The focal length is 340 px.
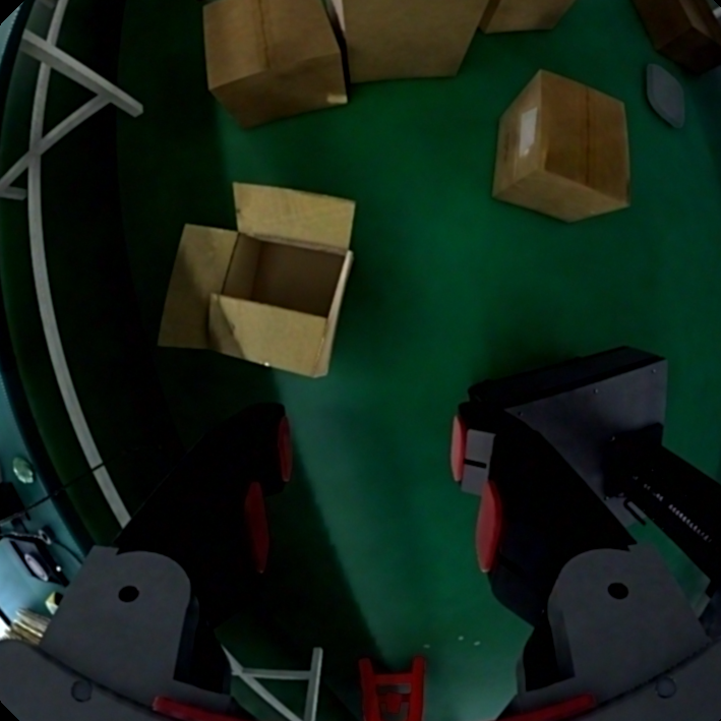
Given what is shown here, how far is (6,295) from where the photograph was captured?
1041 mm

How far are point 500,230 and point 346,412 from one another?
2.504 ft

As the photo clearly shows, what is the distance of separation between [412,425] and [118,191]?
1.368 m

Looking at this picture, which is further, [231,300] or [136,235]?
[136,235]

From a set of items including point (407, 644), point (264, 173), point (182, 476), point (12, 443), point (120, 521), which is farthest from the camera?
point (407, 644)

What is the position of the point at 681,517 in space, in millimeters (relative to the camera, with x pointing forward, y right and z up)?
(438, 664, -325)

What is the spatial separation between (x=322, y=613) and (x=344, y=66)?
2.238 metres

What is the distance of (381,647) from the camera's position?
1395 millimetres

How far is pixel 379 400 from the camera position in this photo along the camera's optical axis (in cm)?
109.0

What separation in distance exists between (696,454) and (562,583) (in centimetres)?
202.4

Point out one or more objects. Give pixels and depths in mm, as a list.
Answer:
- closed cardboard box (558,139): 602 mm
- flat grey slab (659,106): 744 mm
- carton (275,59): 614 mm
- open cardboard box (278,264): 1002 mm
- red plastic stool (374,711): 1096 mm

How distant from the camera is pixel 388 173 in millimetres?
939

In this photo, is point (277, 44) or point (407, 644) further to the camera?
point (407, 644)

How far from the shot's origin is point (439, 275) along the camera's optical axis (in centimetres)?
100.2

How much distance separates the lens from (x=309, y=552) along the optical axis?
123.9 cm

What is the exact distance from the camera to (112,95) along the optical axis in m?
0.699

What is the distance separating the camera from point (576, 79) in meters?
0.811

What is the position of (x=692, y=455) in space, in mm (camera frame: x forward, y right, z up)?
(1123, 1680, -479)
